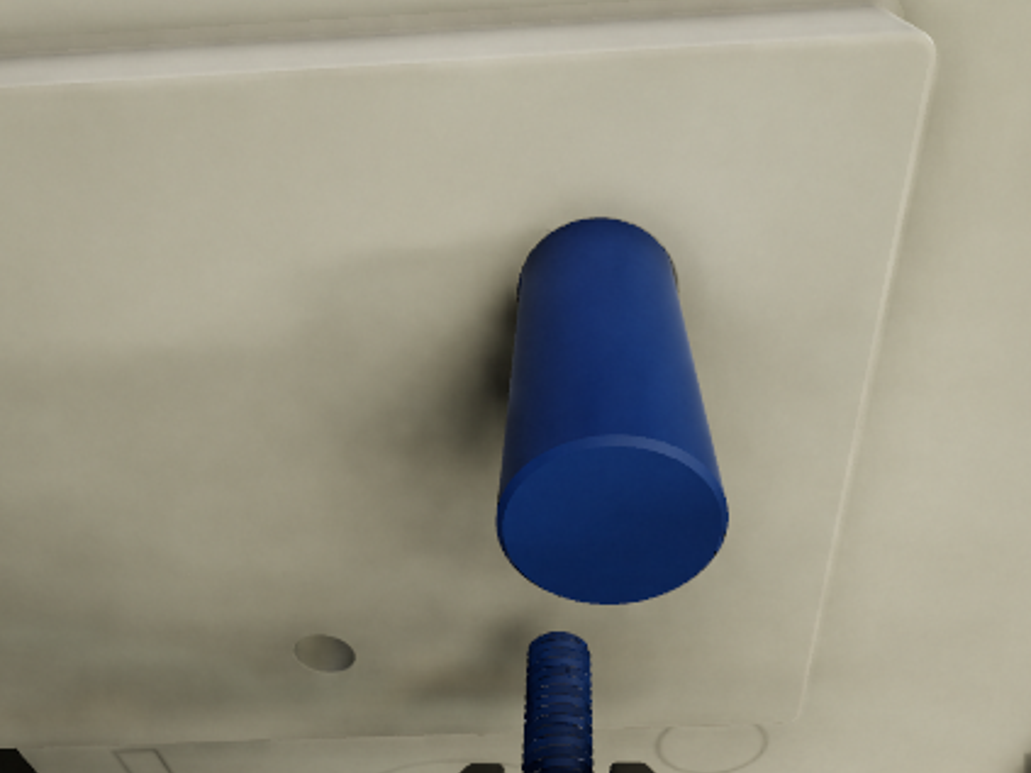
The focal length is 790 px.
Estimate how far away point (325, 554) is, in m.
0.108
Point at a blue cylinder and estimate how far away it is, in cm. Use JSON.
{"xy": [605, 396], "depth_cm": 5.5}
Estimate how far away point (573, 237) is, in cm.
7.7
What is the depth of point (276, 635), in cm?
11.8
